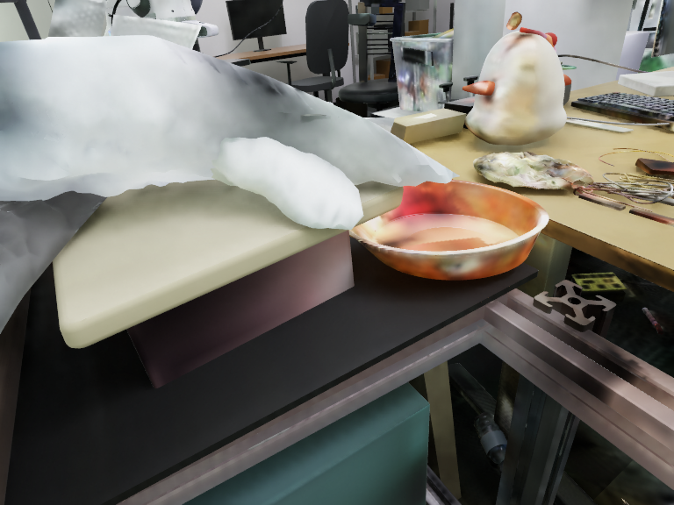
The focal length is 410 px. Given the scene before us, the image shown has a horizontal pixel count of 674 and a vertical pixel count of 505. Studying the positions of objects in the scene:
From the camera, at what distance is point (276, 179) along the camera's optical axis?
280 mm

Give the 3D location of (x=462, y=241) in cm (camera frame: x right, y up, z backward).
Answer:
(12.3, 1.1, -40.2)

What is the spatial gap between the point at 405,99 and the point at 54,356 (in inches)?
65.12

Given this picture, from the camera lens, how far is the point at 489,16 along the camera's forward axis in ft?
4.136

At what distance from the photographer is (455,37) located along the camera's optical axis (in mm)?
1422

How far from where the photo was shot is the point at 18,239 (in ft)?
0.860

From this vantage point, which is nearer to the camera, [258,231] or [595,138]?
[258,231]

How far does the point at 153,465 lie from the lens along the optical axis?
23.6 centimetres

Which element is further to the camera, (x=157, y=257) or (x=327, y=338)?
(x=327, y=338)

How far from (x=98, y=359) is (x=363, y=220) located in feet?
0.768

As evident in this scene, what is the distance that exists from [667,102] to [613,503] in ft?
3.022

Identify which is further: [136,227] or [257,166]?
[136,227]

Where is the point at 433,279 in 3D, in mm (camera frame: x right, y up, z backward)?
(85, -24, -362)

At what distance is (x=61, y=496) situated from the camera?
22.5 cm

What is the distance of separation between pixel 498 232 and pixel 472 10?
121.6cm

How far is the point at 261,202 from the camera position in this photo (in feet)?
1.072

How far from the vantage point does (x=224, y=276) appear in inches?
10.25

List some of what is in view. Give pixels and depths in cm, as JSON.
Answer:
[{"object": "black keyboard", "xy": [643, 108], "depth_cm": 89.9}]
